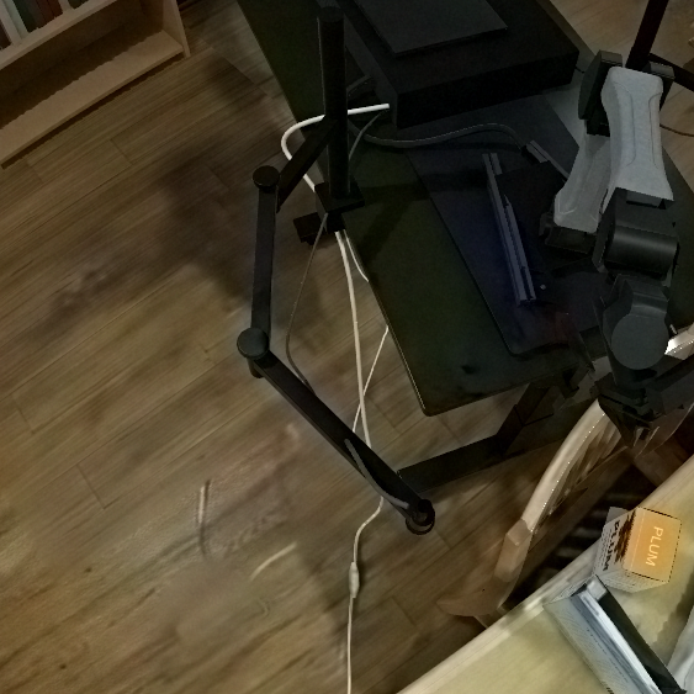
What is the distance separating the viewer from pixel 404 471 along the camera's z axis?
1733 mm

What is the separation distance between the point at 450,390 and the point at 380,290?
19.3 centimetres

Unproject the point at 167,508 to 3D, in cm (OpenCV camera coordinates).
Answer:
(-45.2, 40.9, 178.0)

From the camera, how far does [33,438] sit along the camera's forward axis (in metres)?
1.855

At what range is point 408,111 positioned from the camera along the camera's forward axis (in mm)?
1240

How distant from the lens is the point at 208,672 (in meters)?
1.609

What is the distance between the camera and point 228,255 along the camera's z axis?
2090mm

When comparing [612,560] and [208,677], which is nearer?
[612,560]

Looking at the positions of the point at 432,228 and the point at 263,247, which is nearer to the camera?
the point at 263,247

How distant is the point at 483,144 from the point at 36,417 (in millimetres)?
1381

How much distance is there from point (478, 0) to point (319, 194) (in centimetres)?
51.1

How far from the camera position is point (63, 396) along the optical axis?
190.7cm

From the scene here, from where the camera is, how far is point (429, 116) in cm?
127.2

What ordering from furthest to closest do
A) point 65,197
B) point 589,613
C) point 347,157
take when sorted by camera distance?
point 65,197
point 347,157
point 589,613

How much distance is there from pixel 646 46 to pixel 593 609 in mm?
945

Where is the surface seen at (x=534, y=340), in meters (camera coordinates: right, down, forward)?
(0.283, -0.011, 1.082)

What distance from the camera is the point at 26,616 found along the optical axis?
165.0 centimetres
